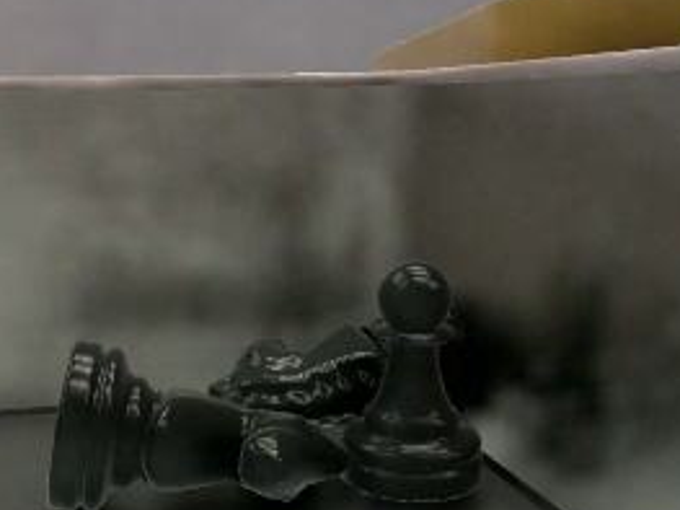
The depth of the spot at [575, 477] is 9.9 cm.
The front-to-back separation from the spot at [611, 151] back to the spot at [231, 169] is 4.2 cm.
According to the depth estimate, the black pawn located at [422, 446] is 10.5 cm from the camera.
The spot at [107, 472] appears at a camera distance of 9.3 cm.
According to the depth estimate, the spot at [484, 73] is 11.2 cm from the camera.
